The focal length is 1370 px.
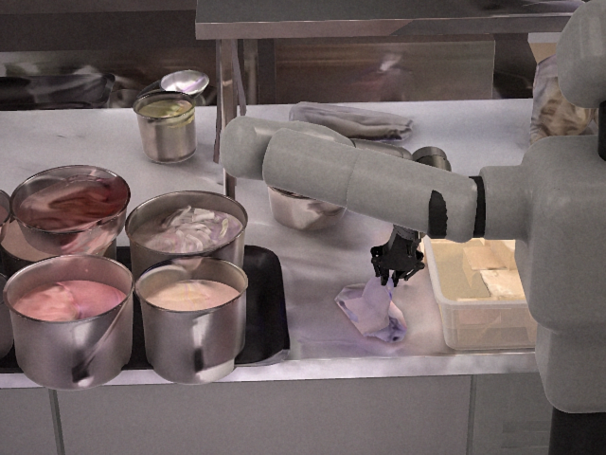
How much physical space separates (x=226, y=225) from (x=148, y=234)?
0.454ft

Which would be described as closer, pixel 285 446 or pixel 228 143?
pixel 228 143

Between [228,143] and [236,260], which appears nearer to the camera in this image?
[228,143]

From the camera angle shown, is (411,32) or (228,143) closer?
(228,143)

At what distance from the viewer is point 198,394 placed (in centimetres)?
234.2

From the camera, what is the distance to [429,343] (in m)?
2.259

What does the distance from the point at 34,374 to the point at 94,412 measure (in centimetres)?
23.2

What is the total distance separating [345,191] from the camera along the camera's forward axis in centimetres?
185.6

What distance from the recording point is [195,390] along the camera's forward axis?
7.667 ft

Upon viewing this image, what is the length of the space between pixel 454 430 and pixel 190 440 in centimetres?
46.0

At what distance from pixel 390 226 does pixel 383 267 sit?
0.315 m

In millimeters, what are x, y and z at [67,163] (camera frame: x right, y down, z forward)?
(-479, -130, 2792)

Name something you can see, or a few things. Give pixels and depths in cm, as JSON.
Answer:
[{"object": "steel pot", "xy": [195, 342], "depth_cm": 211.3}, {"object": "clear plastic tub", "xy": [489, 321], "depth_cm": 219.8}, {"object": "white strips", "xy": [192, 225], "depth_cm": 234.3}, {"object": "steel container", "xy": [166, 148], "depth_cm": 275.8}, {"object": "purple cloth", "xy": [370, 312], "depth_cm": 231.2}]

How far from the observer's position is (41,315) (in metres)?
2.178

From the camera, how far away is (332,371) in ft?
7.340

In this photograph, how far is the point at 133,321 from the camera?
231.5 cm

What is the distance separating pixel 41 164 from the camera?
2.791 meters

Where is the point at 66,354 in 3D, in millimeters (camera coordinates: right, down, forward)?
(-362, 194, 2105)
